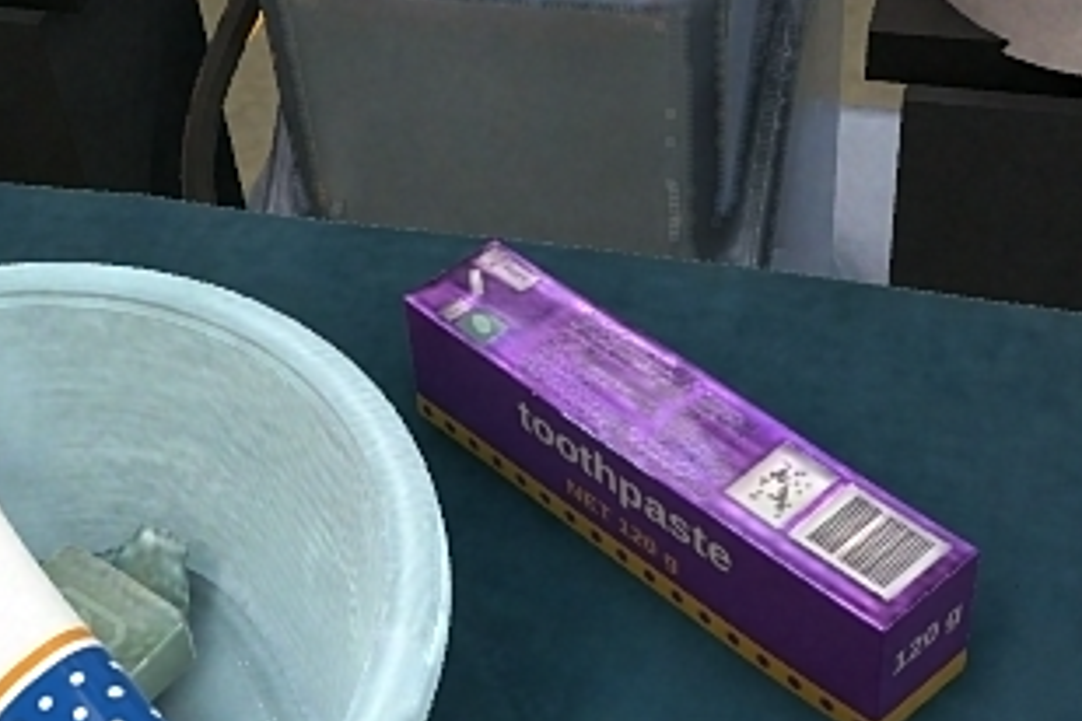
approx. length of the purple toothpaste box at (712, 526) (inches): 8
